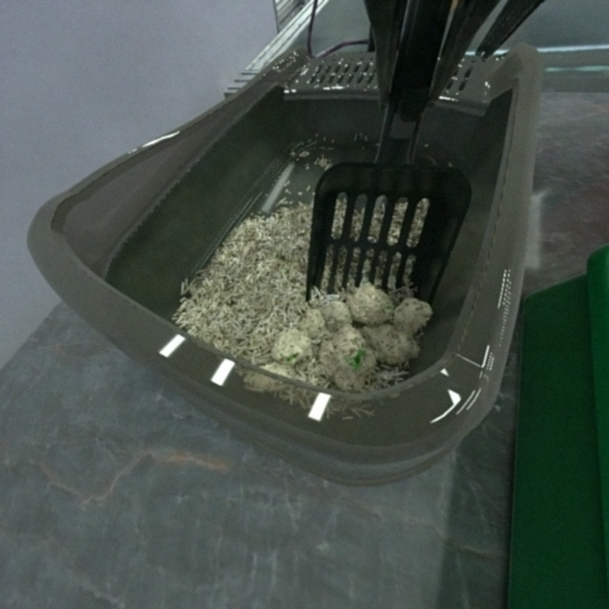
From where this photo was taken, how far away is the surface at x=587, y=136?
A) 10.5 cm
B) 20.9 cm
C) 14.8 cm
Answer: B
depth of the surface at x=392, y=592
A) 10.9 cm
B) 5.7 cm
C) 3.0 cm
D) 20.8 cm
Answer: A
Quick one: depth of the black litter scoop at pixel x=361, y=179?
A) 8.2 cm
B) 13.6 cm
Answer: B
Which is the far one, the surface at x=448, y=164 or the surface at x=254, y=340?
A) the surface at x=254, y=340
B) the surface at x=448, y=164
Answer: B
The surface at x=466, y=605 nearer to the lens than the surface at x=99, y=434?
A) No
B) Yes
Answer: B
How far is the surface at x=405, y=271 from where the picture was taken?
A) 7.9 cm
B) 16.5 cm
Answer: B
